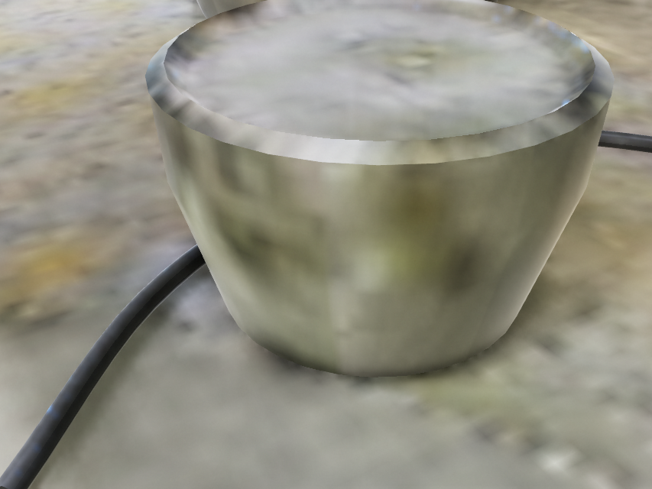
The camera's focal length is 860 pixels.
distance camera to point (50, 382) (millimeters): 225
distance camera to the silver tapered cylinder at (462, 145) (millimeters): 179
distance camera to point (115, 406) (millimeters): 217
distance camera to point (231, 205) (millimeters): 195
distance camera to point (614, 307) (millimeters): 251
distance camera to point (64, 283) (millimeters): 263
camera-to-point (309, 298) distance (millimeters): 205
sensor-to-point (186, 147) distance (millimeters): 197
